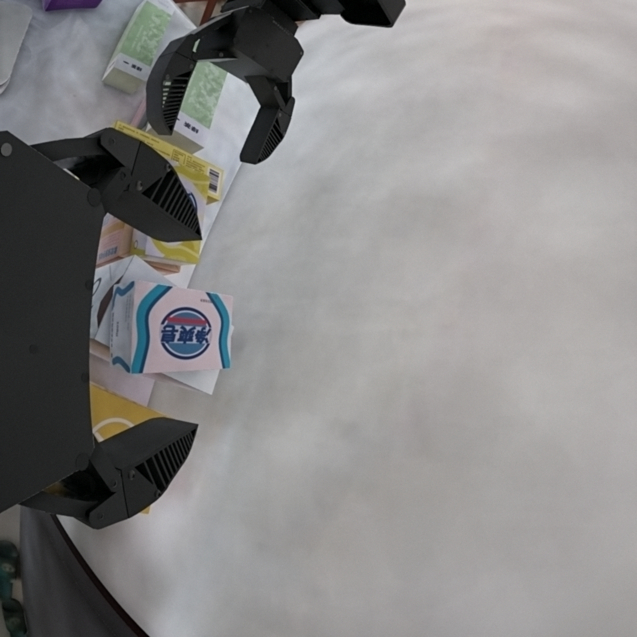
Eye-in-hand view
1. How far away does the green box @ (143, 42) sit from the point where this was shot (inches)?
10.9 in
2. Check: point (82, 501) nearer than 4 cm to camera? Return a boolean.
false
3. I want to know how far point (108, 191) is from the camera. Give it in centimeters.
8.5 cm
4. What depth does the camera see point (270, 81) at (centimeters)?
23.0 cm
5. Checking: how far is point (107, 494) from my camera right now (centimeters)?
8.3 cm
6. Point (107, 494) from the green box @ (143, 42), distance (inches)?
20.5 in
